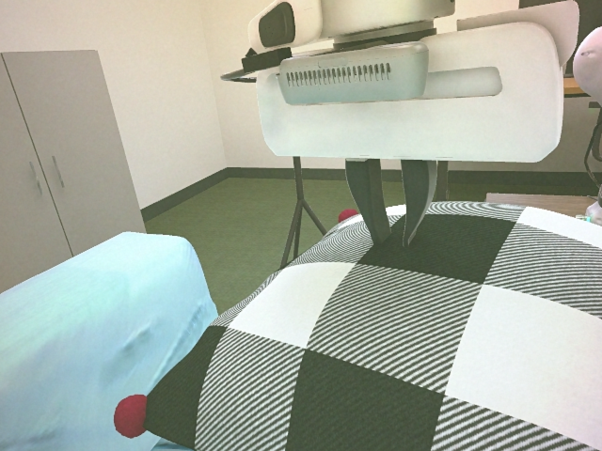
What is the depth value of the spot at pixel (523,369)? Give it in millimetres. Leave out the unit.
201
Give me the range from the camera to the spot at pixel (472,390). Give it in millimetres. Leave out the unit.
203
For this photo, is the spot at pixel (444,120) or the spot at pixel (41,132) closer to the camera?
spot at pixel (444,120)
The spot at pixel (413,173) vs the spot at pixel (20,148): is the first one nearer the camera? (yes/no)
Yes.
